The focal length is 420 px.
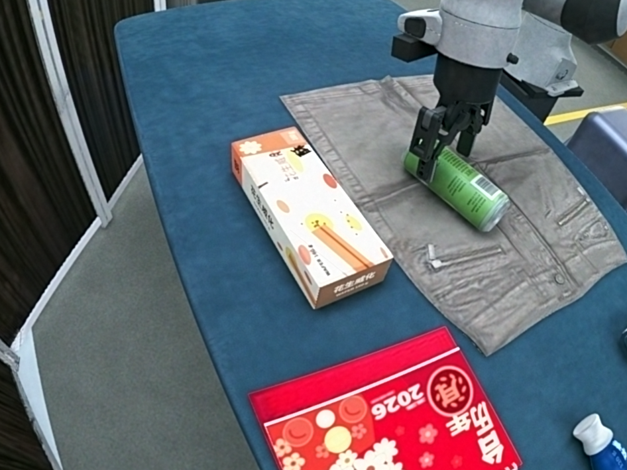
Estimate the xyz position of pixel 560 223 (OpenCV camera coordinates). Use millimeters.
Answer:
(362, -19, 544)

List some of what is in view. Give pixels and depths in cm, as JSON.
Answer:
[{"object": "red desk calendar", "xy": [400, 421], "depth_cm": 35.1}]

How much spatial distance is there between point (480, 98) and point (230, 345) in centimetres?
36.5

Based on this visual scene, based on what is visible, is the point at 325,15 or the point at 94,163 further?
the point at 94,163

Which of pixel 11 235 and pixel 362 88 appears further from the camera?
pixel 11 235

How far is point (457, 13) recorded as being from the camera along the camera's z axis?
1.161ft

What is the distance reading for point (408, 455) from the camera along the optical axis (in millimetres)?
331

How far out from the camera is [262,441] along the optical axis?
33.8 cm

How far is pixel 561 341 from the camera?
428 mm

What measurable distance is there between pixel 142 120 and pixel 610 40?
0.62 m

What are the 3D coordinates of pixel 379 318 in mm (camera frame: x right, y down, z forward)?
(68, 87, 426)

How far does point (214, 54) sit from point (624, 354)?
0.81 m

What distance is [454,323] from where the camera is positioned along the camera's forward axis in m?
0.43

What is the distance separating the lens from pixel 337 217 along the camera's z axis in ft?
1.45

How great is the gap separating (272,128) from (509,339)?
0.42 m

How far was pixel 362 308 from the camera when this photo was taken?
1.416ft

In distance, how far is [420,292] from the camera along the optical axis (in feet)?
1.48
